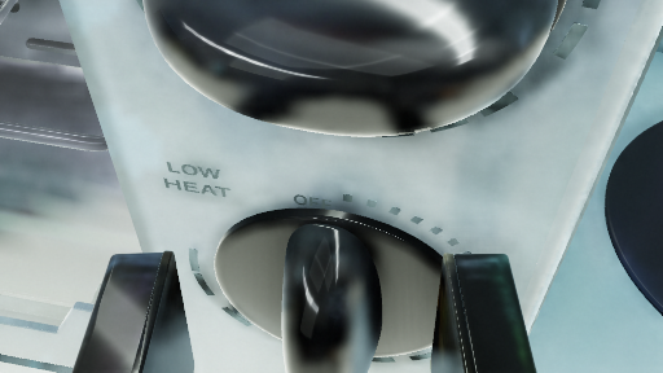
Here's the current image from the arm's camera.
Which is nearer to us in this shot, point 482,100 or point 259,266?
point 482,100
Which is nearer to us in this shot, point 510,242 or point 7,371?
point 510,242
how far away is point 425,166 from the camera in this shot
In cm, please. Digits only.
8.6
